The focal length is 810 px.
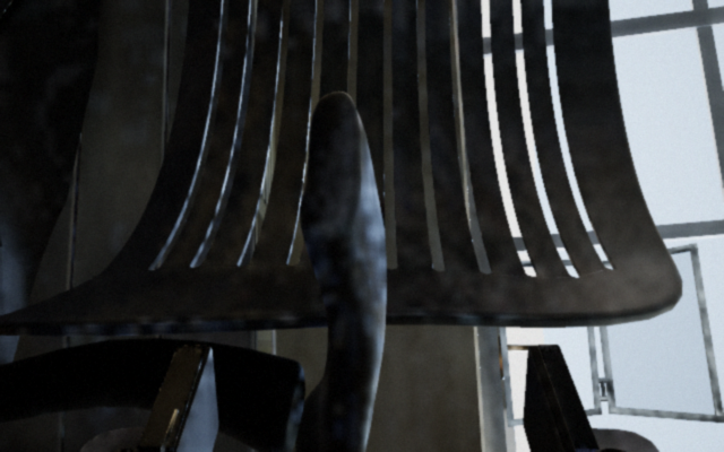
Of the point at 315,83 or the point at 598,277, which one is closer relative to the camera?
the point at 598,277

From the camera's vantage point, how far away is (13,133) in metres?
0.58

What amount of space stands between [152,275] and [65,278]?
0.27m

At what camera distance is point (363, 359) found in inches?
10.62

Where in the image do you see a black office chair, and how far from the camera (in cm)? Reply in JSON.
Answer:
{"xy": [276, 297], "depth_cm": 37.4}

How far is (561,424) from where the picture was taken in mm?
153

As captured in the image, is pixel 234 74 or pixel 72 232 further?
pixel 72 232

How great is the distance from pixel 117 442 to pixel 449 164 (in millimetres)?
398

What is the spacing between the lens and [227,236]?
1.487 ft

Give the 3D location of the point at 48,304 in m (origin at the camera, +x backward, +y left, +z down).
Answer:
(-0.388, 0.150, 0.037)

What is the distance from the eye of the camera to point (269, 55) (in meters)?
0.58

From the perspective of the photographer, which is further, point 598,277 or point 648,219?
point 648,219

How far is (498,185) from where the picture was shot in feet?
1.71

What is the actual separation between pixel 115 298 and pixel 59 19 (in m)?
0.35

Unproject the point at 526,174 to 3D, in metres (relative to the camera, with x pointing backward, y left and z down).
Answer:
(-0.539, -0.109, -0.034)

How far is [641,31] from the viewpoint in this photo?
147.5cm

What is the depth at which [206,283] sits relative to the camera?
1.299ft

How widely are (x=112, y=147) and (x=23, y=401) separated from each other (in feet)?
1.04
